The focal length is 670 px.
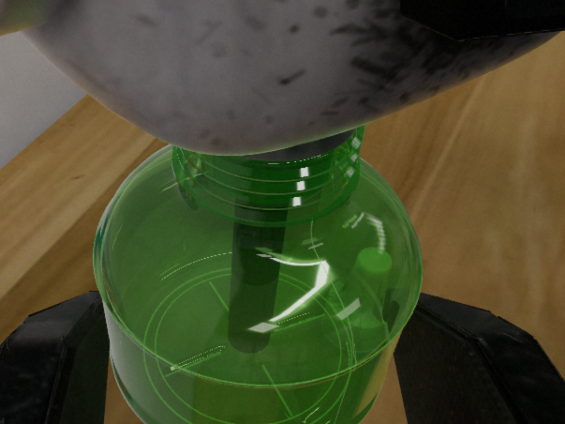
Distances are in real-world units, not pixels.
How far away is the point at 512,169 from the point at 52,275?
244 mm

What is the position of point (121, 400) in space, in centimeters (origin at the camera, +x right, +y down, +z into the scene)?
(-6.3, 7.3, 24.9)

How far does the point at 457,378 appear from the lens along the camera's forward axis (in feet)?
0.265

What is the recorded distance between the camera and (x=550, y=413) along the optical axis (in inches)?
2.70

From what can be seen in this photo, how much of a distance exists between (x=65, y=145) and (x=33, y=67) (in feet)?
0.141

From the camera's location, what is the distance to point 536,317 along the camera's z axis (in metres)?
0.301

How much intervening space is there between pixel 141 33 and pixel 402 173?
1.090 ft

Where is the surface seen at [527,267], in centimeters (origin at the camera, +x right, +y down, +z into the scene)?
(11.3, 2.7, 32.3)

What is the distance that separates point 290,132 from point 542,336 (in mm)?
278

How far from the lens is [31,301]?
27.9cm

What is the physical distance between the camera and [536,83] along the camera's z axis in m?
0.438

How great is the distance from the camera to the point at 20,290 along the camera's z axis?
0.282m

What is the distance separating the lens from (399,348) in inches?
4.03

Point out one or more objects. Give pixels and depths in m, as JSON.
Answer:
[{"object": "green liquid bottle", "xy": [248, 269], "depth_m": 0.078}]

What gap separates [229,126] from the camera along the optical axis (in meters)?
0.044
